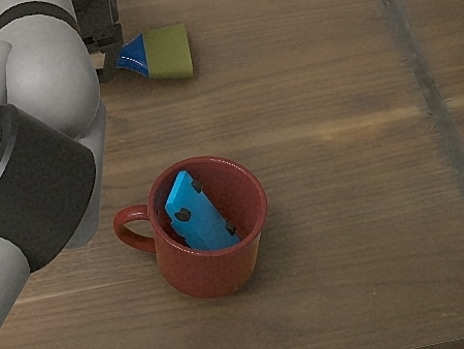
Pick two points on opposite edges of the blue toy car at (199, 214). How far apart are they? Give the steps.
Actual size ≈ 3.6 cm
Edges: (177, 232), (212, 205)
Apparent size = √((212 - 177)² + (232 - 205)²) = 44 px
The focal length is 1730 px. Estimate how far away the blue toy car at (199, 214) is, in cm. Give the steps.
Depth = focal length · actual size / apparent size = 1730 · 3.6 / 44 = 141.5 cm
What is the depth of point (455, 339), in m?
1.358
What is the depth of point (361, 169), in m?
1.459
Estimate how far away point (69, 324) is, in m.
1.374
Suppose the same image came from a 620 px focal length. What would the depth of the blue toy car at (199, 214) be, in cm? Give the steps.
Depth = focal length · actual size / apparent size = 620 · 3.6 / 44 = 50.7 cm
